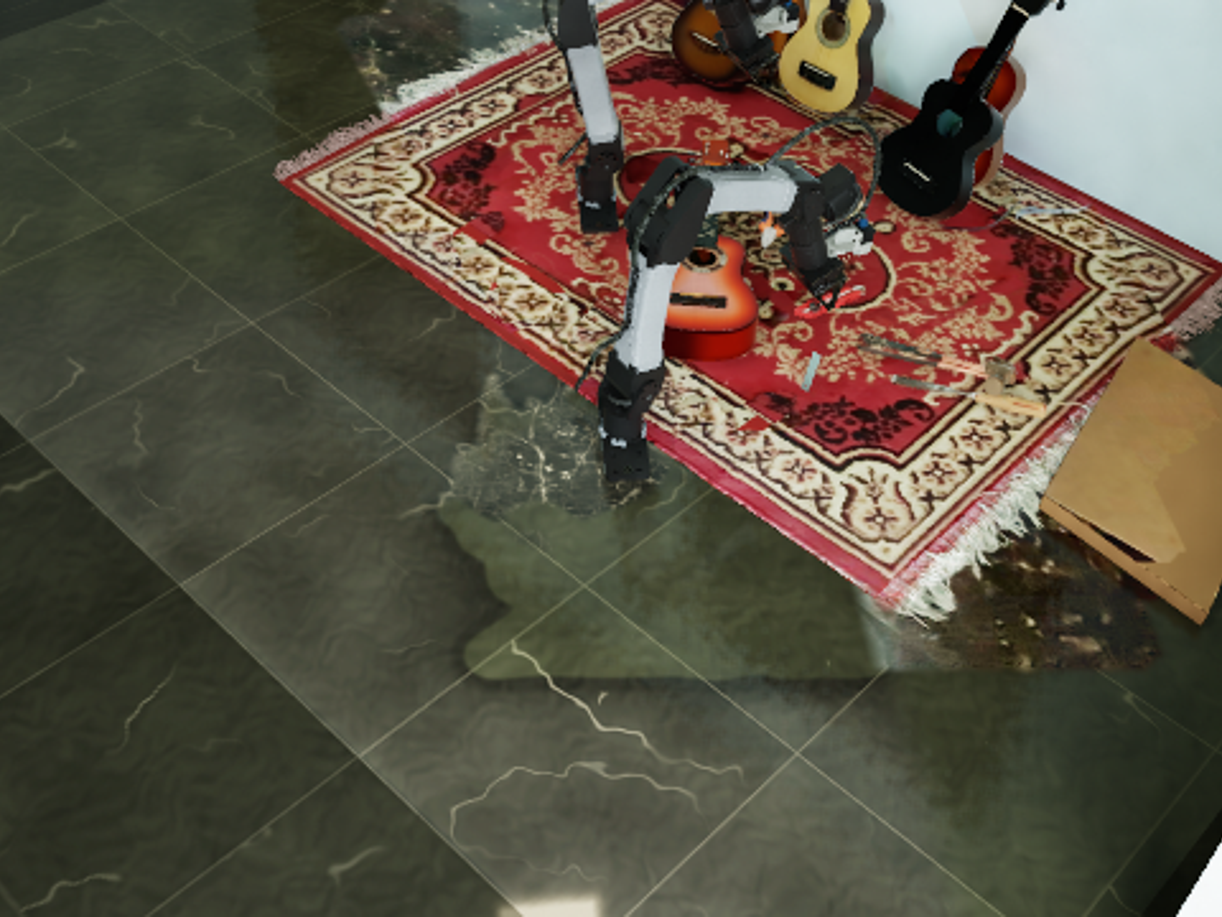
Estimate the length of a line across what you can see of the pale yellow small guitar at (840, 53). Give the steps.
Real size ≈ 18.3 cm
Endpoints: (786, 44), (872, 59)
Size in the image = √((872 − 786)² + (59 − 44)²) = 87 px
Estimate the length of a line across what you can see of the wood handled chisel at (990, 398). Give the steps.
Real size ≈ 25.9 cm
Endpoints: (891, 377), (1045, 411)
Size in the image = √((1045 − 891)² + (411 − 377)²) = 158 px
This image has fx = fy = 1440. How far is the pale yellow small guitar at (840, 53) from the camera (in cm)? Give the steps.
Depth = focal length × real size / size in the image = 1440 × 18.3 / 87 = 302.9 cm
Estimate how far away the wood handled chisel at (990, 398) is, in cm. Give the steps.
Depth = focal length × real size / size in the image = 1440 × 25.9 / 158 = 236.1 cm
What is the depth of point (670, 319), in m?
2.368
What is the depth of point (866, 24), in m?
2.813
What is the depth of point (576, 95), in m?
2.520
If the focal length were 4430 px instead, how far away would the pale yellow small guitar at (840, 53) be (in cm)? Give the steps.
Depth = focal length × real size / size in the image = 4430 × 18.3 / 87 = 931.8 cm
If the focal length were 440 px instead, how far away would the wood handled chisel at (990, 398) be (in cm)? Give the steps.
Depth = focal length × real size / size in the image = 440 × 25.9 / 158 = 72.1 cm
